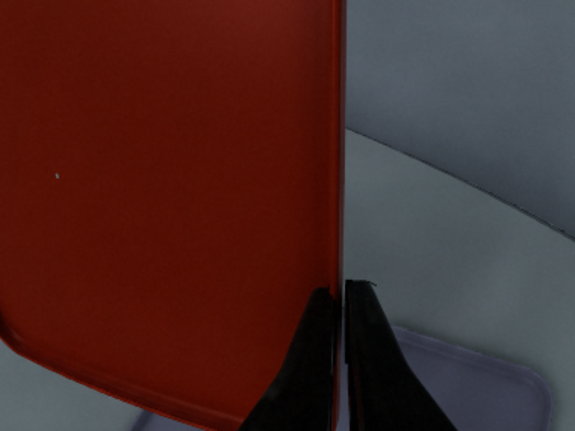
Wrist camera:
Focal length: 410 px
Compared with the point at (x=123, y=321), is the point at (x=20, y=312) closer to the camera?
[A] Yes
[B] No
B
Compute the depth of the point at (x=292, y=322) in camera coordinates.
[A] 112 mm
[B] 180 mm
A
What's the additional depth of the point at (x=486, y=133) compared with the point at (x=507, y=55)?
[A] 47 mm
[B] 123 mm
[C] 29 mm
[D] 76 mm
D
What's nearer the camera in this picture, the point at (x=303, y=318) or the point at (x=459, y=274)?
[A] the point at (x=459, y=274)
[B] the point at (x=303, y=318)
B
